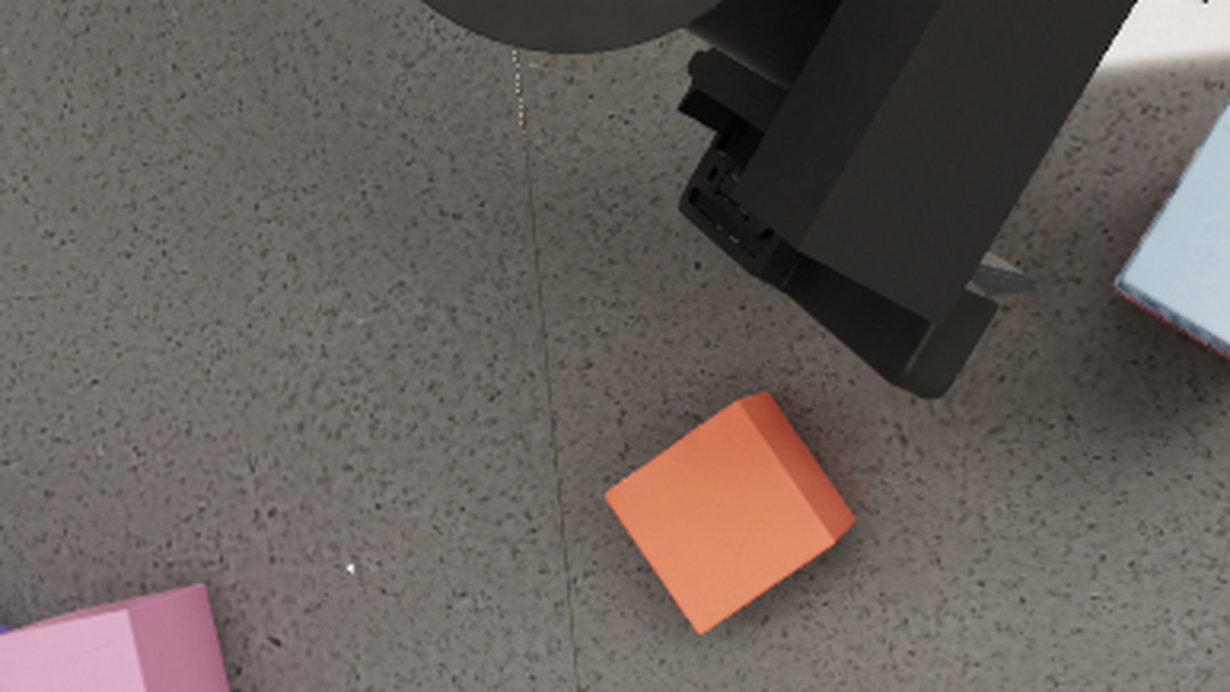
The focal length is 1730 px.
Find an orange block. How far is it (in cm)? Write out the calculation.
Pixel: (747, 518)
Edges: (682, 438), (779, 580)
Size in pixels = √((779 - 682)² + (580 - 438)²) = 172 px
Real size ≈ 5.5 cm
Depth = focal length · real size / size in pixels = 1730 · 5.5 / 172 = 55.3 cm
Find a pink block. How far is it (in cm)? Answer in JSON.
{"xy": [170, 664], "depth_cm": 60.6}
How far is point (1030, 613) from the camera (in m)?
0.596
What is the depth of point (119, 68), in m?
0.635
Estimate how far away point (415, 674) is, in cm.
63.1
